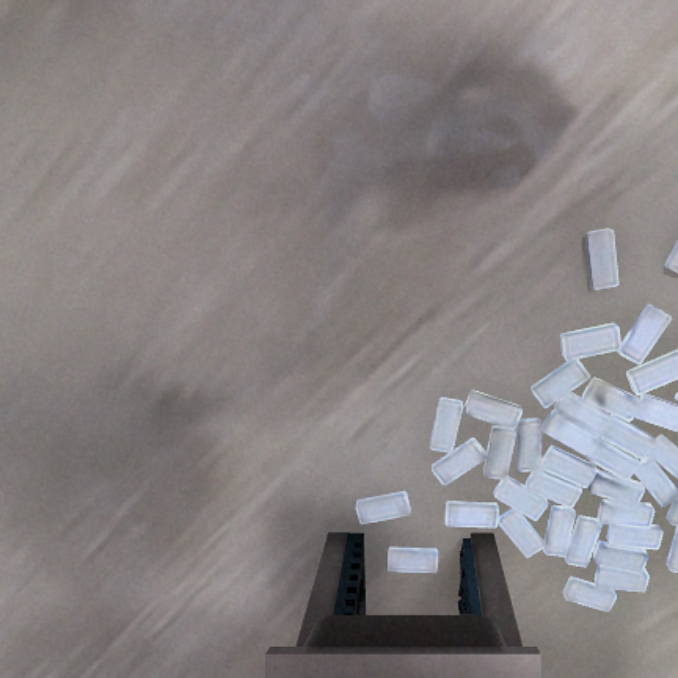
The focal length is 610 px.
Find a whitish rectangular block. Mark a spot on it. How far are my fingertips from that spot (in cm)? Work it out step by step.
Where the fingertips would meet: pixel (410, 573), depth ≈ 15.6 cm
Whitish rectangular block: pixel (429, 564), depth ≈ 15.2 cm
Ahead = object depth − fingertip depth = 15.2 − 15.6 = -0.4 cm
Right of the fingertips ≈ 0.5 cm
Down from the fingertips ≈ -0.4 cm
Straight-line distance = √(ahead² + right² + down²) = √((-0.4)² + 0.5² + (-0.4)²) = 0.8 cm
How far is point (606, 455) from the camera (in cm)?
14.3
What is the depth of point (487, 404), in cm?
13.9
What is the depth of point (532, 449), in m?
0.14
